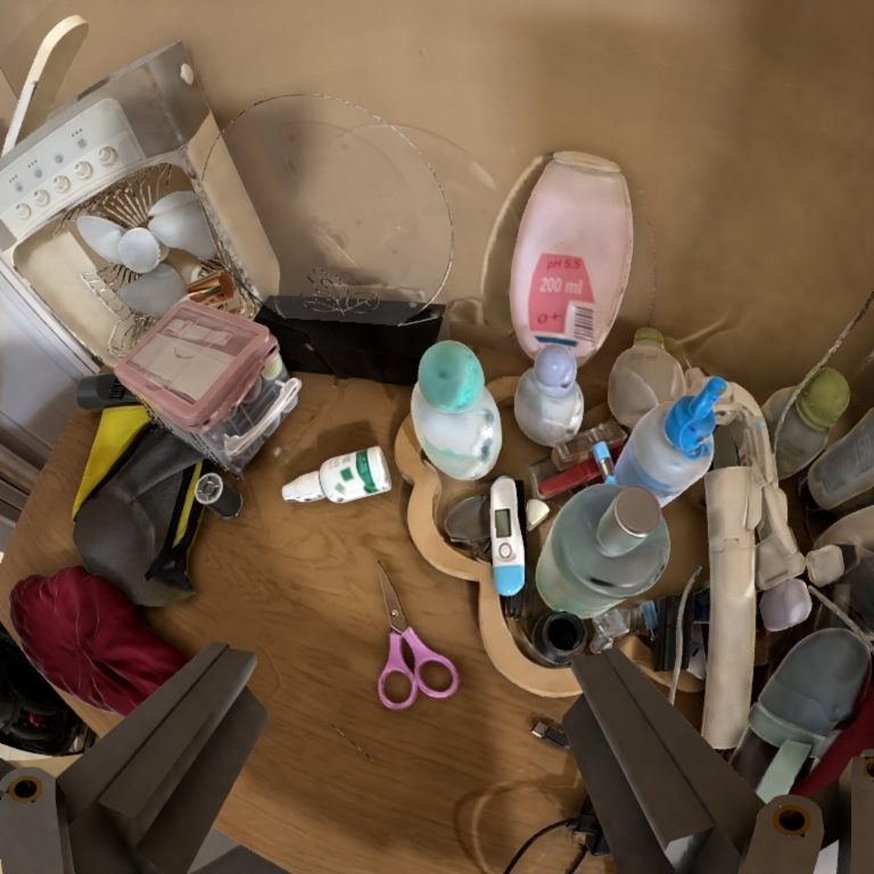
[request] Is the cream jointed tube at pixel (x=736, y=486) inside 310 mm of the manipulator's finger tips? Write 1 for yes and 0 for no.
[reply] 1
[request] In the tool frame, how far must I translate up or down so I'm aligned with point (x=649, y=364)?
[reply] 99 mm up.
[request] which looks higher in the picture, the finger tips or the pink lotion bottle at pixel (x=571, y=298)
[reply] The pink lotion bottle at pixel (x=571, y=298).
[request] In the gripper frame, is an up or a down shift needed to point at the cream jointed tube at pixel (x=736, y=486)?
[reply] Up.
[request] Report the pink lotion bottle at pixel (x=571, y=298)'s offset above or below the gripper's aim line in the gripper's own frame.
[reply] 143 mm up.
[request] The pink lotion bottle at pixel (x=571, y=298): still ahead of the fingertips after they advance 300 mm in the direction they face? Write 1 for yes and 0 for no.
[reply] 0
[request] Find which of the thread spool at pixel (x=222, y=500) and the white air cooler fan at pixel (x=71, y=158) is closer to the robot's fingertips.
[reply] The thread spool.
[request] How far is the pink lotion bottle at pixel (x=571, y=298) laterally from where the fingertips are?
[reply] 97 mm to the right.
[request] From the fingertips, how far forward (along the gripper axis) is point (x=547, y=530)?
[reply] About 181 mm.
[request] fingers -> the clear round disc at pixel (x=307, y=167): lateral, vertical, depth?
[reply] 74 mm to the left, 219 mm up, 145 mm forward.
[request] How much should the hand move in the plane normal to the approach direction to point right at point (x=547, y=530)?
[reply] 79 mm to the right, 12 mm down.
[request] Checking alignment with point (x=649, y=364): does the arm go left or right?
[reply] Right.
